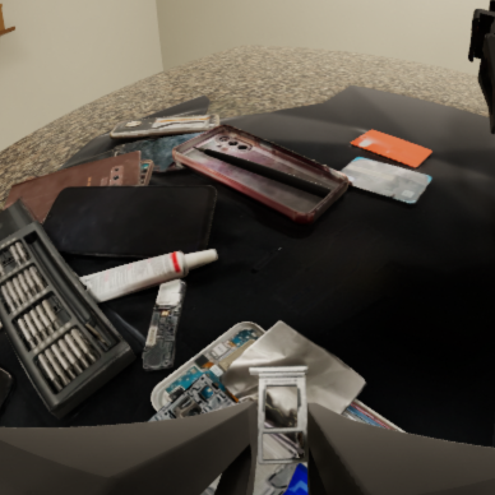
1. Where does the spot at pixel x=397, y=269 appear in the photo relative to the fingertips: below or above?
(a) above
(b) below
(a) above
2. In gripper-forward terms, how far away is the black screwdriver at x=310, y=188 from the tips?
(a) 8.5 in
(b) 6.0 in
(a) 8.5 in
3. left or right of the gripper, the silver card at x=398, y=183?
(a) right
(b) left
(a) right
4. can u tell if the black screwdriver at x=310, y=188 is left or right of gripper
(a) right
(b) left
(a) right
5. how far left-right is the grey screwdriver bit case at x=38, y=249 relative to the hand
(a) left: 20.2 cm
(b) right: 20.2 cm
(a) left: 20.2 cm
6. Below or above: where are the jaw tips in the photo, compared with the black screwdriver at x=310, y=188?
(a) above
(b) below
(b) below
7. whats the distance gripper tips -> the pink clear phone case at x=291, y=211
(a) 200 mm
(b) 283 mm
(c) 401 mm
(a) 200 mm
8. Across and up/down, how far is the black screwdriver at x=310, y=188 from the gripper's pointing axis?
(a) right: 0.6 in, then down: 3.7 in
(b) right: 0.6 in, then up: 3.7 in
(b) right: 0.6 in, then up: 3.7 in
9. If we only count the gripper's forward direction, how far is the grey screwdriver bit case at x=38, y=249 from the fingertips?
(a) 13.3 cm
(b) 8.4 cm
(a) 13.3 cm
